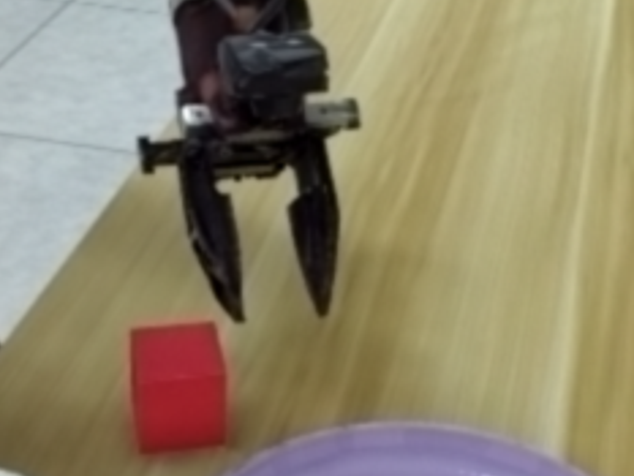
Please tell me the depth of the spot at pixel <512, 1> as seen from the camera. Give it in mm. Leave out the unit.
1095
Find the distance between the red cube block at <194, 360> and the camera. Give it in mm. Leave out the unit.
610
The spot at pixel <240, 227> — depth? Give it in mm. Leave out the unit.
784
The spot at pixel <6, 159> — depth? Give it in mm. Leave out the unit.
2352
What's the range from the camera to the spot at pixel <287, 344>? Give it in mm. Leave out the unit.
691
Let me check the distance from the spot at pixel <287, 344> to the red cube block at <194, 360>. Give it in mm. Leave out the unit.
89
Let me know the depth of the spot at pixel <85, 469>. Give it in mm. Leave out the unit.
610
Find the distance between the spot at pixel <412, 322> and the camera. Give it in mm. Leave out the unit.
710
